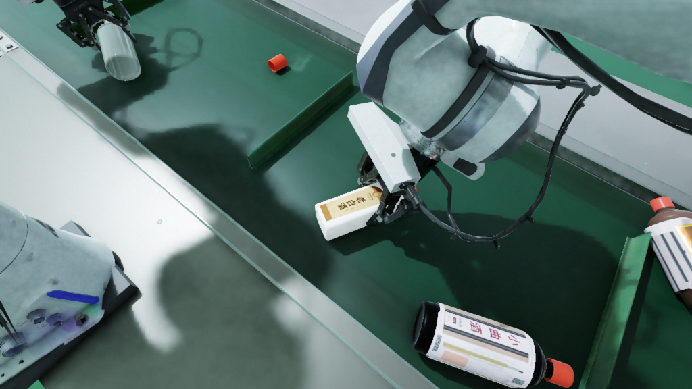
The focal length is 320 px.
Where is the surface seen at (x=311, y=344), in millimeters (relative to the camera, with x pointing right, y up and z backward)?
(-51, -219, -460)

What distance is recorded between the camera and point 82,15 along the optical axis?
69.5cm

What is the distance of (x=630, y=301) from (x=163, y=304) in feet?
2.321

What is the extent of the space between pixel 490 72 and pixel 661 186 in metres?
0.584

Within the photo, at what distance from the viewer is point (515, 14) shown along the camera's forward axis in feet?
0.491

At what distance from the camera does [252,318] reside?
47.7 centimetres

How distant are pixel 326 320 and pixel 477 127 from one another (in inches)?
13.26

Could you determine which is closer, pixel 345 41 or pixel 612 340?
pixel 612 340

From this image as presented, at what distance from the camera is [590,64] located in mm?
160

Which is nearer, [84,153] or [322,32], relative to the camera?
[84,153]

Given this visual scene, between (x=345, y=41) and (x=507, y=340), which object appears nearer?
(x=507, y=340)

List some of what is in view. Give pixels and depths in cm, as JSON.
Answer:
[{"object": "clear bottle", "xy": [118, 47], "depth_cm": 70.2}, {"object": "white bottle", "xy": [357, 209], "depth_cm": 52.0}, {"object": "black bottle", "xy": [494, 356], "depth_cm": 40.2}, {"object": "green belt cleat", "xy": [606, 356], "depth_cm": 45.1}]

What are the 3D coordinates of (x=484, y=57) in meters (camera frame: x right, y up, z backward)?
(0.113, 0.113, -0.259)

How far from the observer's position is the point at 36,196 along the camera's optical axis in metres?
0.574

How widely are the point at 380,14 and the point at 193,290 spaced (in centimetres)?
83.4

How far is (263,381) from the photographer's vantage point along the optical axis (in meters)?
0.437

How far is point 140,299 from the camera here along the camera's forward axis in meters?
0.488

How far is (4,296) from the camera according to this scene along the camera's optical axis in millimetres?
366
